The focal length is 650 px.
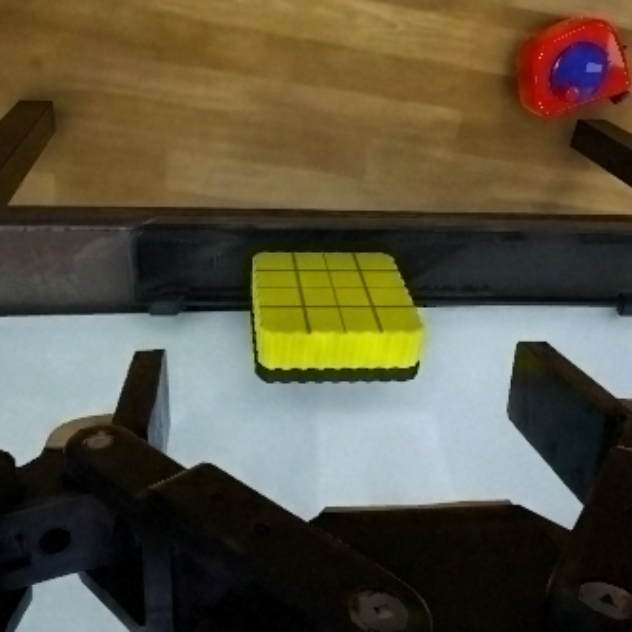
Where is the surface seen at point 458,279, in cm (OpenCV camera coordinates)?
(5.4, -1.4, 25.1)

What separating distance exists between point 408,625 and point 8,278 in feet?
0.670

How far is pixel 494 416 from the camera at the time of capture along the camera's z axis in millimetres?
244

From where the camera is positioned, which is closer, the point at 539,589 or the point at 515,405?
the point at 539,589

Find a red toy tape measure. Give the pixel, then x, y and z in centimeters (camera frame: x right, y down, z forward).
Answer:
(555,57), at (13.8, -15.0, 38.1)

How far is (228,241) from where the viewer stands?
0.228 m

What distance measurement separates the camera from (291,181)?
0.431 metres

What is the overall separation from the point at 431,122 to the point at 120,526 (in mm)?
368

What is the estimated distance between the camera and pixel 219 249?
229 mm

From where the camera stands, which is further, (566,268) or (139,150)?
(139,150)

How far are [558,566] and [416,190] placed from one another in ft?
1.272

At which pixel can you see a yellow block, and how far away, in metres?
[369, 298], 0.211 metres

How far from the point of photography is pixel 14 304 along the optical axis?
0.769 feet

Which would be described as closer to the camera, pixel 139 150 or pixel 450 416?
pixel 450 416

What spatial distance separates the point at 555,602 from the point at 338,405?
164 mm

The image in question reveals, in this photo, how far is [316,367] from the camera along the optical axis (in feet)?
0.660

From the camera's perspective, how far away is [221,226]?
21.8 centimetres

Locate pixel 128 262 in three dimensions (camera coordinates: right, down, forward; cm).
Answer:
(-6.5, -1.9, 22.1)

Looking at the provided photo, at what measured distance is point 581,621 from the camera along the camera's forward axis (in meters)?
0.072
